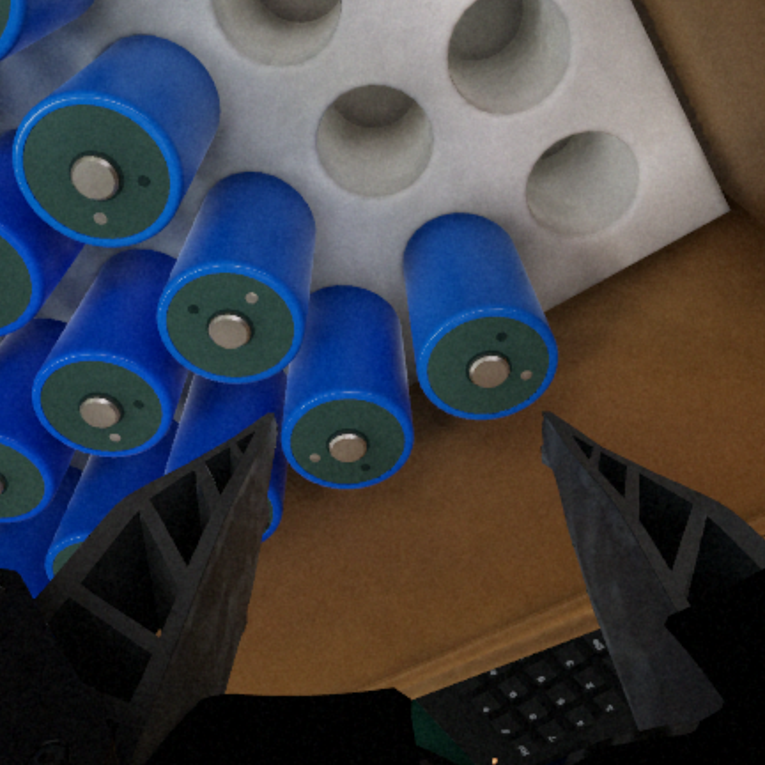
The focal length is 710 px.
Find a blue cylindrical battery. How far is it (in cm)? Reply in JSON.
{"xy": [454, 261], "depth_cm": 21.4}
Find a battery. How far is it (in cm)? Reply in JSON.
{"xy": [98, 381], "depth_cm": 20.0}
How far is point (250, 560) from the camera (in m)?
0.114
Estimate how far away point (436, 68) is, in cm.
21.5
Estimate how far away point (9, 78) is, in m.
0.215
